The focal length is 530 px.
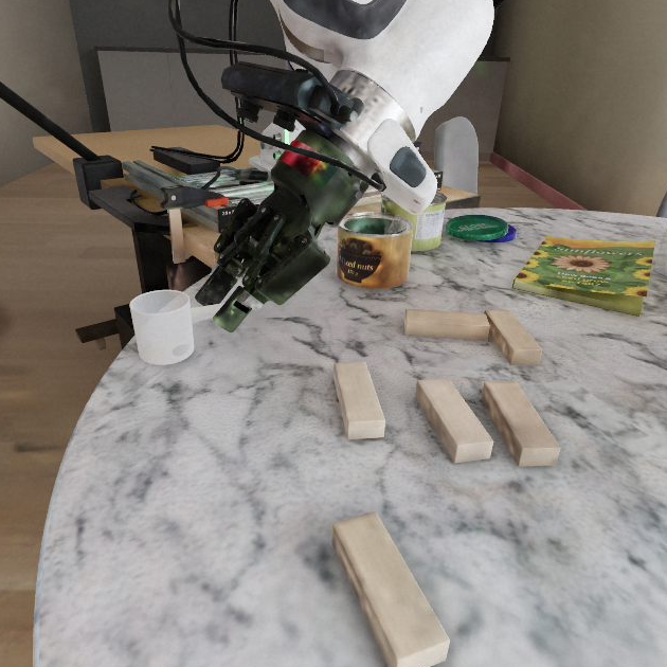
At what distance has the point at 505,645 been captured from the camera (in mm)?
238

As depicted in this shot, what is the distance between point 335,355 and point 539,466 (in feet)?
0.612

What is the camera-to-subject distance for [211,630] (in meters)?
0.240

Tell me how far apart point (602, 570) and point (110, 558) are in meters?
0.254

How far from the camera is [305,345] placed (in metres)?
0.467

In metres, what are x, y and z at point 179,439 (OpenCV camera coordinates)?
(-0.103, 0.071, 0.353)

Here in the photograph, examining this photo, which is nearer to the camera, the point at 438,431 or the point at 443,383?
the point at 438,431

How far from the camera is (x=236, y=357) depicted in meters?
0.447

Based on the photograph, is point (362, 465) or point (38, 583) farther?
point (362, 465)

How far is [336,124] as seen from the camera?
1.153 feet

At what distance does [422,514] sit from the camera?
303mm

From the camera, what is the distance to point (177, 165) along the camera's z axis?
1.083 meters

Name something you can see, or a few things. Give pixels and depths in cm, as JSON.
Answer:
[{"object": "wooden block", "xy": [395, 629], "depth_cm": 22.7}, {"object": "open can", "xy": [363, 250], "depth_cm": 55.5}, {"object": "sunflower book", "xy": [604, 270], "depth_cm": 59.8}, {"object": "small translucent cup", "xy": [170, 313], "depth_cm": 41.1}, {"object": "green plastic can lid", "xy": [481, 226], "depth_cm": 75.1}]

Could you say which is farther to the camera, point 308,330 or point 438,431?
point 308,330

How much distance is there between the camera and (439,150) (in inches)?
52.51

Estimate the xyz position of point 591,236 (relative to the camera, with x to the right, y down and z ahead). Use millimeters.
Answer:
(372, -140, 761)

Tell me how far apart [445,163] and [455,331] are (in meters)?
0.995

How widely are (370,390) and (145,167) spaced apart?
855 mm
